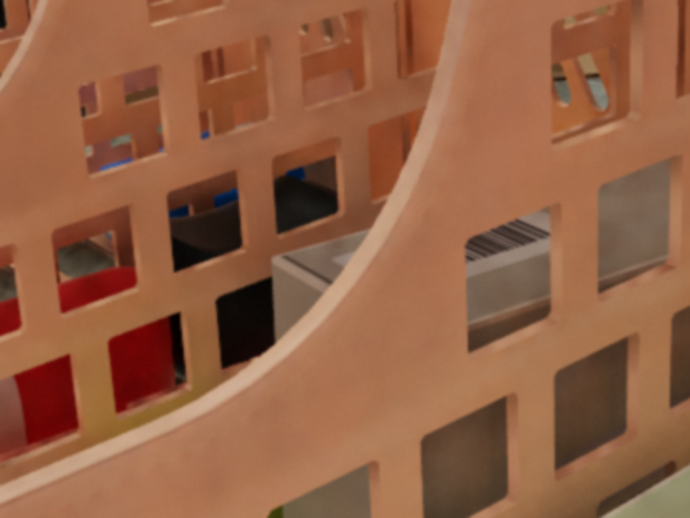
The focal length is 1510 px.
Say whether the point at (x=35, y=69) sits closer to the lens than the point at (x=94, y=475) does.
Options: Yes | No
No
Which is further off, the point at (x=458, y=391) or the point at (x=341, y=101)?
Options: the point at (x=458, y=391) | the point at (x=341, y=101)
the point at (x=341, y=101)
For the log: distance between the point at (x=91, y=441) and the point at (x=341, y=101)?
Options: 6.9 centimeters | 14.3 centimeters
6.9 centimeters
